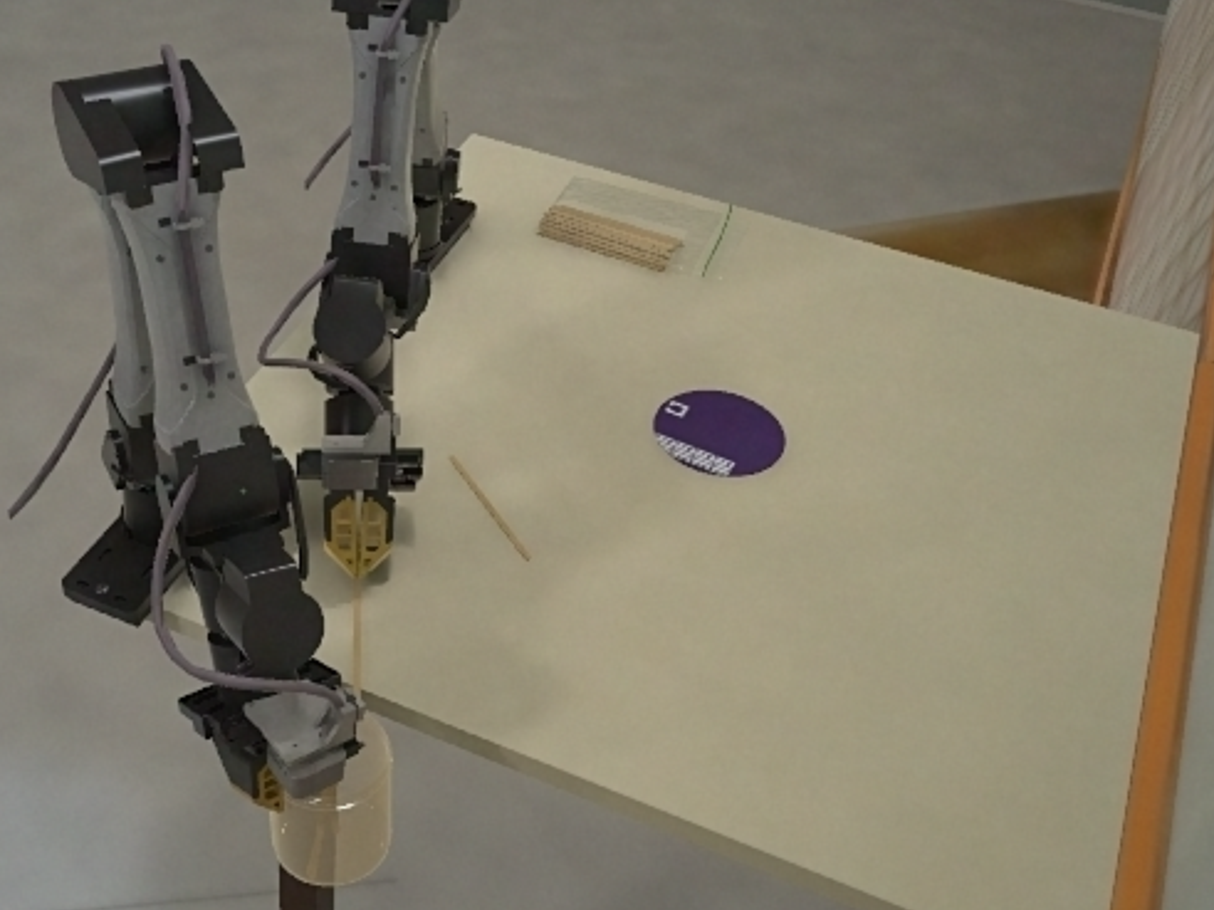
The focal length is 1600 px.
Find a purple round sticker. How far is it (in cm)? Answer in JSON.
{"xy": [740, 448], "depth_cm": 142.7}
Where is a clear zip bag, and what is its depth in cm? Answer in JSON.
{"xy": [594, 231], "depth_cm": 166.8}
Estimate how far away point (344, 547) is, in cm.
131.6
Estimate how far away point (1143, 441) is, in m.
1.46
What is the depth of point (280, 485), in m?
1.09
